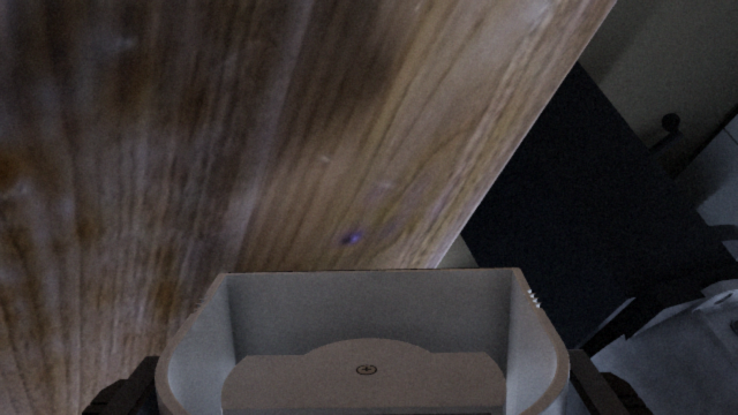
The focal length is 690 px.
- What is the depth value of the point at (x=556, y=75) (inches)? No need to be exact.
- Roughly 10 inches.
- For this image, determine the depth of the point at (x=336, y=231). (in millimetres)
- Around 272 millimetres.
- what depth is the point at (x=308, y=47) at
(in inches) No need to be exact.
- I'd say 7 inches.
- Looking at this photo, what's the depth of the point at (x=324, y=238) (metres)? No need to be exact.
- About 0.27 metres.
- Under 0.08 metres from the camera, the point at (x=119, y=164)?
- no
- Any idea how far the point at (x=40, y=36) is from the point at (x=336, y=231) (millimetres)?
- Roughly 141 millimetres in a straight line.
